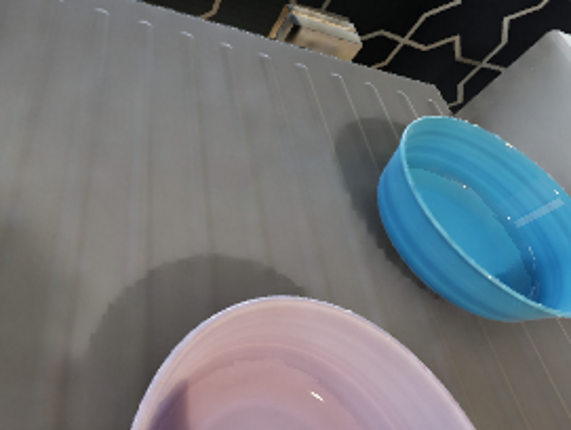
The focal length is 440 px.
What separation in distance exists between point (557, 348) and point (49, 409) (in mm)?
256

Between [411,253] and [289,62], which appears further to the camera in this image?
[289,62]

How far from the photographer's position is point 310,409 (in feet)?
0.57

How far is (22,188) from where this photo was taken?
0.16 metres

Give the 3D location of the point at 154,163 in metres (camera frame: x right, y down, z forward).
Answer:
(-0.067, -0.026, 0.205)

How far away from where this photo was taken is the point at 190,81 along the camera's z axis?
0.25 meters

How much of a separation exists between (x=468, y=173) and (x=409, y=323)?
0.380 ft

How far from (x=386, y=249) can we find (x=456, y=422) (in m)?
0.10

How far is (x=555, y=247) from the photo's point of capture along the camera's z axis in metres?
0.29

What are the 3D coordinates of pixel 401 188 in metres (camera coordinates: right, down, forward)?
(0.049, -0.014, 0.231)

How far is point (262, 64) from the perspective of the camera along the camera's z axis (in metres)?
0.30

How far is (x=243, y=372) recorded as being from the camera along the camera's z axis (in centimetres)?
16.5

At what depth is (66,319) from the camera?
14.6 centimetres

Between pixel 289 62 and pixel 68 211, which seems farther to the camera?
pixel 289 62

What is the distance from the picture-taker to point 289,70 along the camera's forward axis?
309 mm

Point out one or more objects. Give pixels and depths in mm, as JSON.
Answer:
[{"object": "blue bowl", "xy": [513, 245], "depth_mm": 298}]

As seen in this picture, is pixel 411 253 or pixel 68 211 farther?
pixel 411 253

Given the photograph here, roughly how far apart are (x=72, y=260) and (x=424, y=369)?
0.422 feet
